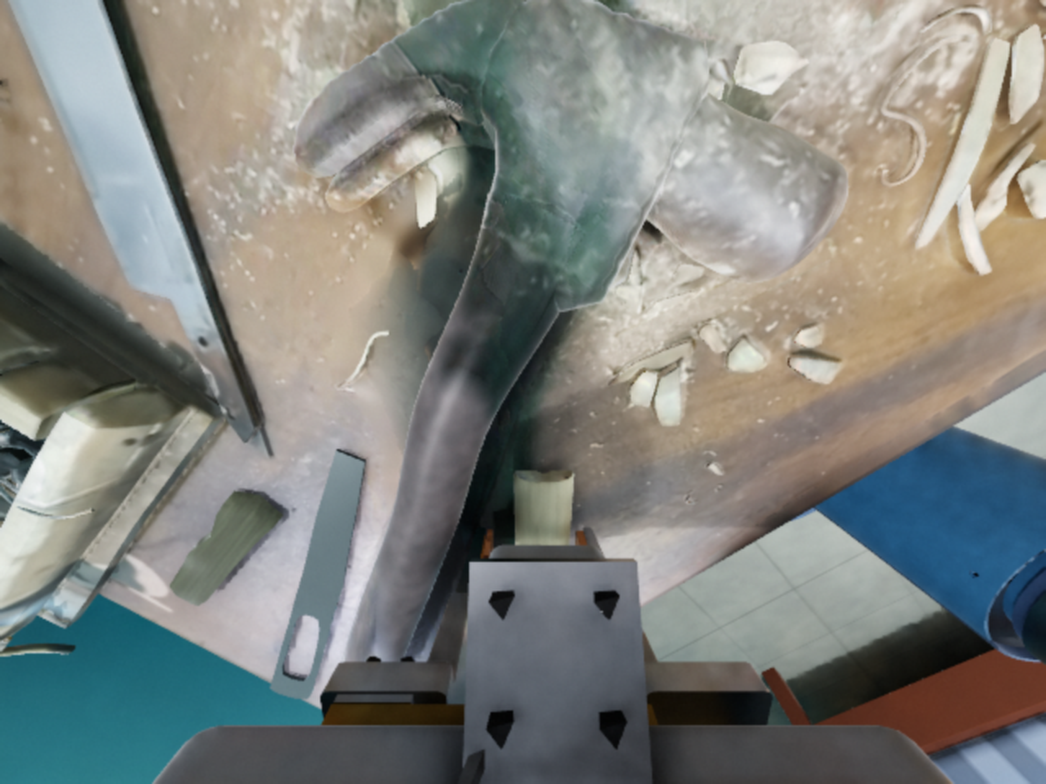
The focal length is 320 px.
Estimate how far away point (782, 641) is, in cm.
122.6
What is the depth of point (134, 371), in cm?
11.8
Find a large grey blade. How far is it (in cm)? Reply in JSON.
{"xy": [80, 49], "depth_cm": 9.0}
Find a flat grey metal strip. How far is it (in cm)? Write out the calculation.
Location: (340, 489)
Opposite edges: (302, 570), (344, 581)
Span in pixels = √((344 − 302)² + (581 − 570)²) = 43 px
True span ≈ 2.0 cm
Depth = focal length × true span ÷ span in pixels = 320 × 2.0 ÷ 43 = 14.9 cm
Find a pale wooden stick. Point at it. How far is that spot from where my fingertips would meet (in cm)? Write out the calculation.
Where the fingertips would meet: at (534, 546), depth ≈ 14.0 cm
Pale wooden stick: at (553, 498), depth ≈ 13.3 cm
Forward = object depth − fingertip depth = 13.3 − 14.0 = -0.7 cm
Right of the fingertips ≈ 0.8 cm
Down from the fingertips ≈ -2.2 cm
Distance = √(forward² + right² + down²) = √((-0.7)² + 0.8² + (-2.2)²) = 2.4 cm
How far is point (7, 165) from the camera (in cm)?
10.2
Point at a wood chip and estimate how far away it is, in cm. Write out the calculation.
Location: (827, 369)
Opposite edges: (789, 366), (835, 373)
Span in pixels = √((835 − 789)² + (373 − 366)²) = 47 px
True span ≈ 1.8 cm
Depth = focal length × true span ÷ span in pixels = 320 × 1.8 ÷ 47 = 12.3 cm
